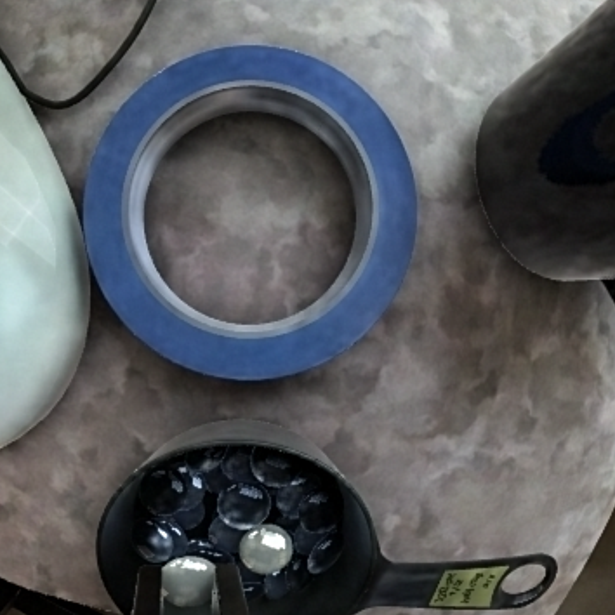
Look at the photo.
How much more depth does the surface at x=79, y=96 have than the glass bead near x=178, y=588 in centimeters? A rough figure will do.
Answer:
Around 4 cm deeper.
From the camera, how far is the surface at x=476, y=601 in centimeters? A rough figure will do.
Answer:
Roughly 15 cm.
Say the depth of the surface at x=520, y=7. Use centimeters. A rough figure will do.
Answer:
18 cm or so.
